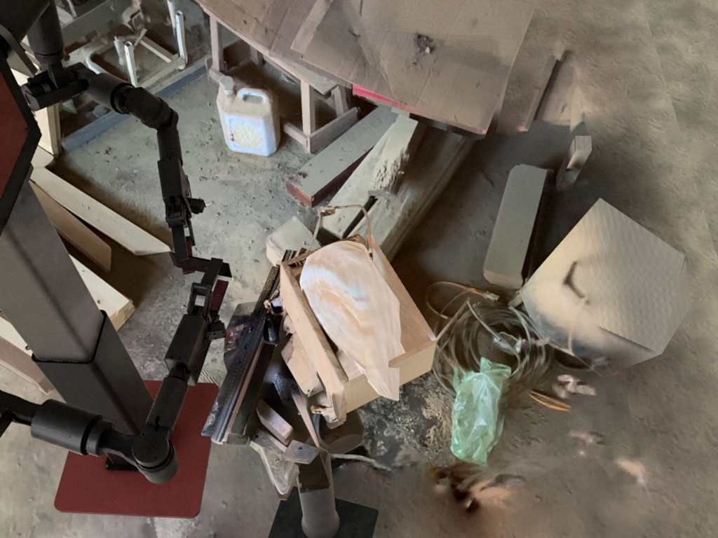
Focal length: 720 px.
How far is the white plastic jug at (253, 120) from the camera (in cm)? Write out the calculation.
True size ≈ 20.7 cm
Edge pixels: (225, 120), (273, 120)
Size in pixels = 273 - 225 = 48 px
Distance = focal length × true size / size in pixels = 720 × 20.7 / 48 = 310.5 cm
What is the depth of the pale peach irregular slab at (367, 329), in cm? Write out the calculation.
True size ≈ 27.3 cm
Edge pixels: (324, 246), (398, 389)
Size in pixels = √((398 - 324)² + (389 - 246)²) = 161 px
Distance = focal length × true size / size in pixels = 720 × 27.3 / 161 = 122.1 cm
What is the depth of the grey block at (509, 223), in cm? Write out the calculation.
True size ≈ 16.3 cm
Edge pixels: (495, 221), (536, 229)
Size in pixels = √((536 - 495)² + (229 - 221)²) = 42 px
Distance = focal length × true size / size in pixels = 720 × 16.3 / 42 = 279.4 cm
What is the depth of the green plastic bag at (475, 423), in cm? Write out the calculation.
True size ≈ 29.8 cm
Edge pixels: (473, 458), (479, 373)
Size in pixels = √((479 - 473)² + (458 - 373)²) = 85 px
Distance = focal length × true size / size in pixels = 720 × 29.8 / 85 = 252.4 cm
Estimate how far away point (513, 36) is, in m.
2.924
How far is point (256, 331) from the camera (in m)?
1.495
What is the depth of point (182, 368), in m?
1.258
